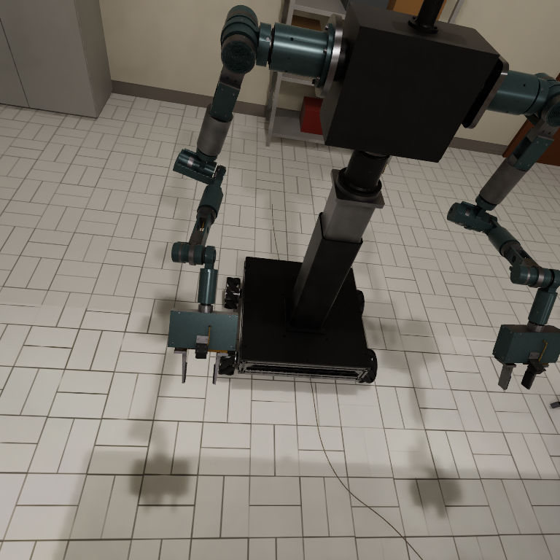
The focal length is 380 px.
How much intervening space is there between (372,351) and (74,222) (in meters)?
1.76

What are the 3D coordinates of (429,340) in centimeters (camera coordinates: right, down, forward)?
(81.6, 32.7, 206.7)

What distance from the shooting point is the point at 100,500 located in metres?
1.35

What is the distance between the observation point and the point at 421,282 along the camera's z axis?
2337 millimetres

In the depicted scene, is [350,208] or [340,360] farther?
[340,360]

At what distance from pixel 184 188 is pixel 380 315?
1480 mm

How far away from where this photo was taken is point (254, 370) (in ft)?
5.20

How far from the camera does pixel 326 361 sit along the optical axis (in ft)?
5.14

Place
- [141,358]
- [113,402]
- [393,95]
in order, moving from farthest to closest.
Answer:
[141,358]
[113,402]
[393,95]

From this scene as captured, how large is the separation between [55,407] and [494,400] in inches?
78.87

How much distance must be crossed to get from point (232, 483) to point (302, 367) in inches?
20.37

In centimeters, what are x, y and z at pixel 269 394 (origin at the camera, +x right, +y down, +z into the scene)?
(-4.8, 51.6, 170.7)

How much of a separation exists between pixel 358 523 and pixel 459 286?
5.004ft

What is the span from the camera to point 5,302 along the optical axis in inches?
69.28

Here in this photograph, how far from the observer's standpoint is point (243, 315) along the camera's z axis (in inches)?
64.43

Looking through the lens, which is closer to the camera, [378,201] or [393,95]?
[393,95]

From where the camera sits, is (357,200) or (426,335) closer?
(357,200)

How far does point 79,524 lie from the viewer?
4.247 feet

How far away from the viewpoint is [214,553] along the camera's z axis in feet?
4.30

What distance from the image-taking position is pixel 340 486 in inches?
59.79

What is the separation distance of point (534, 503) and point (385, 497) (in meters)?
0.67

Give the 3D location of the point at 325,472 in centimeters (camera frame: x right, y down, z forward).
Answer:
(18.5, 78.1, 154.3)

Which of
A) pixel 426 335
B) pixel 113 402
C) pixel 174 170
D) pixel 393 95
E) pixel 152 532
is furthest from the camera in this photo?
pixel 426 335
